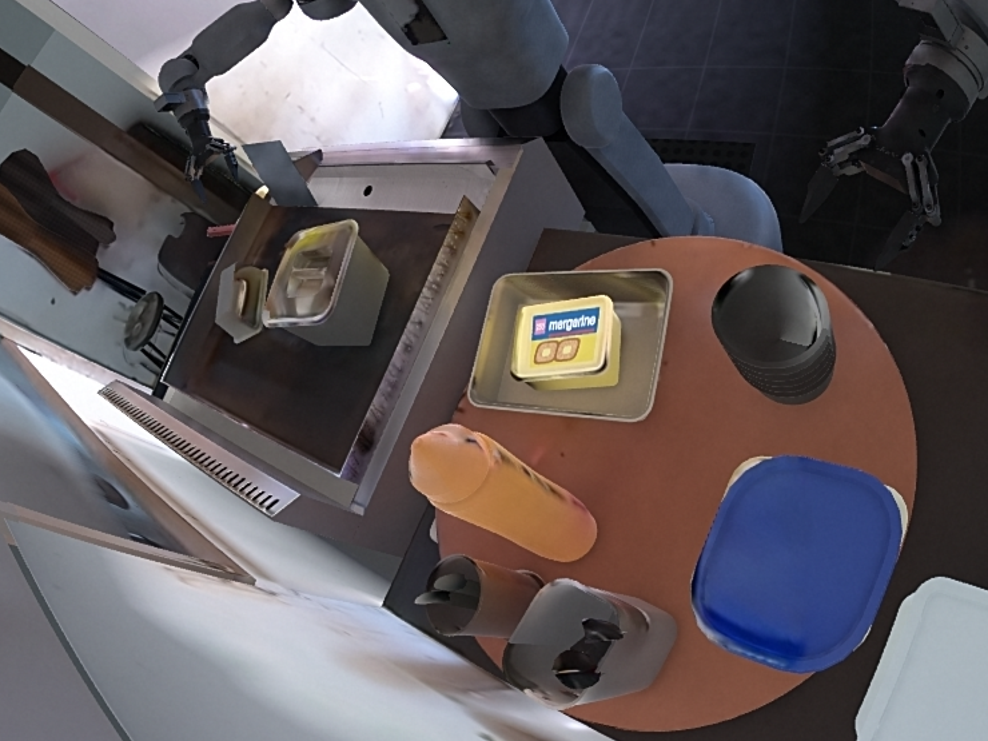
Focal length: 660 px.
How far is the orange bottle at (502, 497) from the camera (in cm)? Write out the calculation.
Physical size: about 7.1 cm
Opposite edges: (483, 527), (525, 464)
Size in the image = sqrt((525 - 483)^2 + (527 - 464)^2) = 76 px
Distance = focal length * physical size / size in the image = 660 * 7.1 / 76 = 61.7 cm
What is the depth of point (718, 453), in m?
0.661
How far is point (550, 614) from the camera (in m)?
0.563
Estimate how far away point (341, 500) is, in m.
0.860
